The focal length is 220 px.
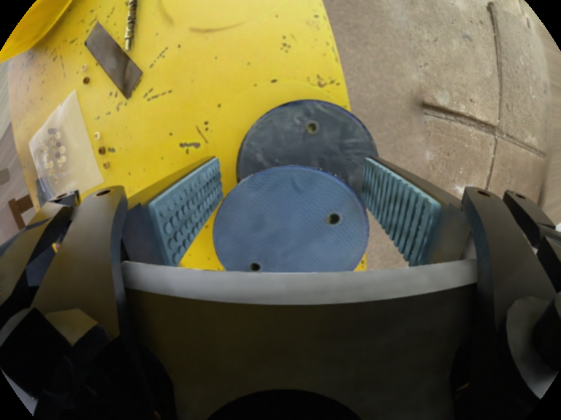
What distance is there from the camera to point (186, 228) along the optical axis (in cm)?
6.9

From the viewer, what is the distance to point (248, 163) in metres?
0.127

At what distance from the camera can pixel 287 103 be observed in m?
0.112

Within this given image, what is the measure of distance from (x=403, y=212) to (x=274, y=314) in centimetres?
6.1

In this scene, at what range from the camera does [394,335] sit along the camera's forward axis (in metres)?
0.016

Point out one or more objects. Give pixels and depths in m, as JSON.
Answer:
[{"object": "grey brown flat strip", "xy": [112, 50], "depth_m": 0.094}, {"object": "ringed rod", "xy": [131, 36], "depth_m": 0.089}]

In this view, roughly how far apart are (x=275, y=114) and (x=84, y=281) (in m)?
0.118

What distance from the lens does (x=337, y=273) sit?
0.081 ft

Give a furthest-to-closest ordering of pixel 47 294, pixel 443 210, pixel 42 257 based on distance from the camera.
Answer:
pixel 42 257
pixel 443 210
pixel 47 294

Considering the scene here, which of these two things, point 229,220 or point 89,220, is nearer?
point 89,220

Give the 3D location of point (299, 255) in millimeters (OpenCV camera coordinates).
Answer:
(10, 26, 122)

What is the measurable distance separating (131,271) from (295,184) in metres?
0.087

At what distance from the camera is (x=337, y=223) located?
0.114 meters

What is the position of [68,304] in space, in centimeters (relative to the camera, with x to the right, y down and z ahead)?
(-1.9, 0.8, 1.2)

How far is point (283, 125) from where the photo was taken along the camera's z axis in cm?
11.7

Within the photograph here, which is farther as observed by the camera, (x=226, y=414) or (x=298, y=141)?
(x=298, y=141)

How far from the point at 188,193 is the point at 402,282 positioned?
0.066 metres

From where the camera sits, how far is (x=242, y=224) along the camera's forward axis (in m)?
0.114
